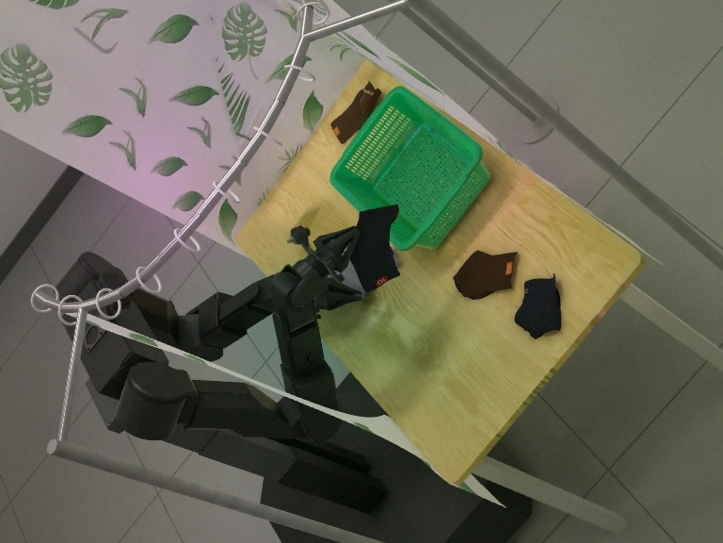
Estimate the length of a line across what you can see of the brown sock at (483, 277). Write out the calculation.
Actual size: about 9.4 cm
Edges: (483, 297), (485, 253)
Size in the image = sqrt((485 - 483)^2 + (297 - 253)^2) = 44 px
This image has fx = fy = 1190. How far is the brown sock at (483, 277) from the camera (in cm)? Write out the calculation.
Distance = focal length * actual size / size in the image = 1190 * 9.4 / 44 = 254.2 cm
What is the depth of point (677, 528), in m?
2.807
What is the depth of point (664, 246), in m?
3.106
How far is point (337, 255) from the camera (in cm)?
233.1
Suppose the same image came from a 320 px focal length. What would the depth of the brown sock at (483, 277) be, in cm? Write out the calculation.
Distance = focal length * actual size / size in the image = 320 * 9.4 / 44 = 68.4 cm
